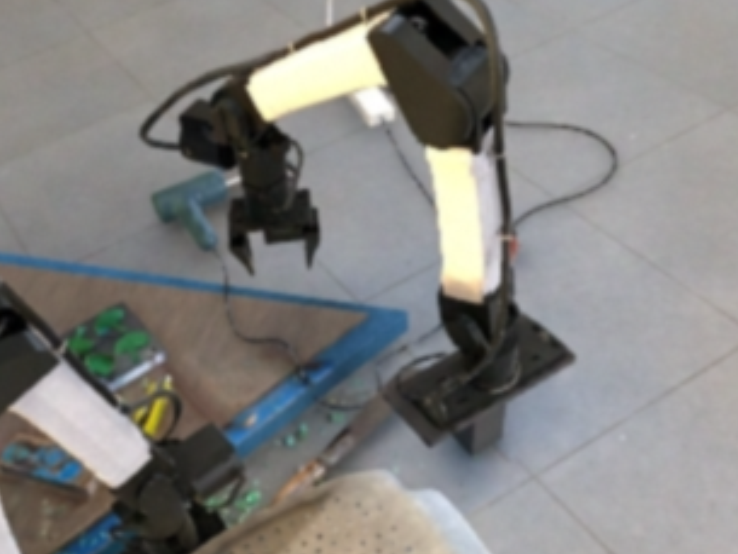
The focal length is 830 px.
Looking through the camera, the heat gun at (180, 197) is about 1.5 m away.
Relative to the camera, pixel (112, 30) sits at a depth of 2.1 m.
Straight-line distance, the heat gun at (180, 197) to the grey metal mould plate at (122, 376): 0.4 m.
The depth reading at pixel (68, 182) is 1.6 m.
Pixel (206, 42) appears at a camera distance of 2.0 m.
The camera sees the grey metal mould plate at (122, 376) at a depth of 1.2 m.
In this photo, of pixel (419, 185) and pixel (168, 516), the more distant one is pixel (419, 185).
